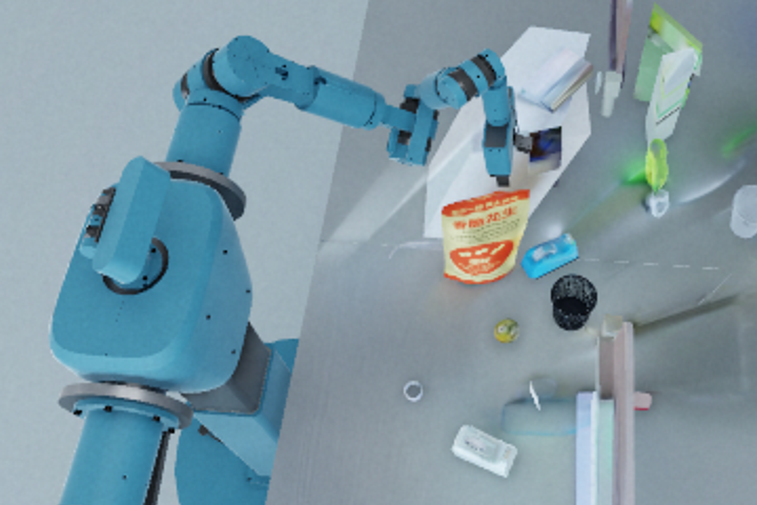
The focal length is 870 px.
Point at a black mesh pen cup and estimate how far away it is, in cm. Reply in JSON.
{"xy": [575, 312], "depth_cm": 178.7}
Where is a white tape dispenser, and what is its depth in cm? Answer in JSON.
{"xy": [501, 457], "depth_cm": 159.3}
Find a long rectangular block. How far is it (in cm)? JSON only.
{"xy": [612, 371], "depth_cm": 158.4}
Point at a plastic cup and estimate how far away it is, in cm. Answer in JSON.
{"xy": [747, 213], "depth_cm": 178.4}
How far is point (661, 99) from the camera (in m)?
1.835
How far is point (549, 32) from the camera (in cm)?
199.5
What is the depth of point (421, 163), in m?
1.645
